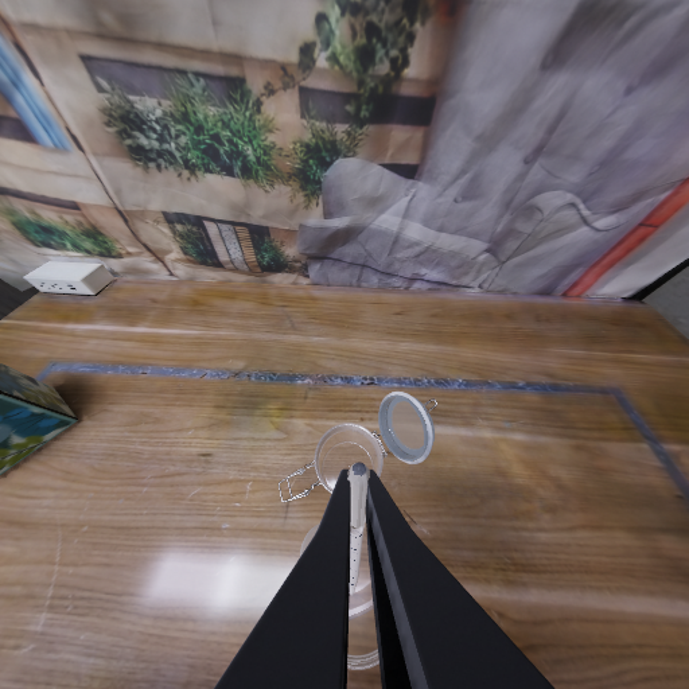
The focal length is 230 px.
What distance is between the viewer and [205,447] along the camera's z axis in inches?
13.68

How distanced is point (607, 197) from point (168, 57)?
27.40 inches

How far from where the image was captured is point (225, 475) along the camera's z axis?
1.064 ft

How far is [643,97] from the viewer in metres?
0.295

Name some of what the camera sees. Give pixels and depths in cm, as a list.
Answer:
- white box (70, 279): 52.5 cm
- clear container (361, 446): 34.8 cm

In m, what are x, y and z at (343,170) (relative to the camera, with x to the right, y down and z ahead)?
(-0.001, -0.282, 0.372)

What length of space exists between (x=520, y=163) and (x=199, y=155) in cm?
51.5

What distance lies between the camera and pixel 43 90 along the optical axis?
0.320 m

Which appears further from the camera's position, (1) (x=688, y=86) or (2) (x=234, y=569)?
(1) (x=688, y=86)

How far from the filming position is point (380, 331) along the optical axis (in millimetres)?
490

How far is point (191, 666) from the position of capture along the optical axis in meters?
0.224

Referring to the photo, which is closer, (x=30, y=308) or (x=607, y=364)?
(x=607, y=364)

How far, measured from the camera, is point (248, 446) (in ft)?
1.144

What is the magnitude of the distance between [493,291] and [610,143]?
0.918 ft

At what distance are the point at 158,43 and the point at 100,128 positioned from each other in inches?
6.18

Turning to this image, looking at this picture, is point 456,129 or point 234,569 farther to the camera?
point 456,129

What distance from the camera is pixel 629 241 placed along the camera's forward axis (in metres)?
0.451

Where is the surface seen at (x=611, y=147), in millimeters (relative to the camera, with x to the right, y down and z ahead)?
(390, -288, 336)
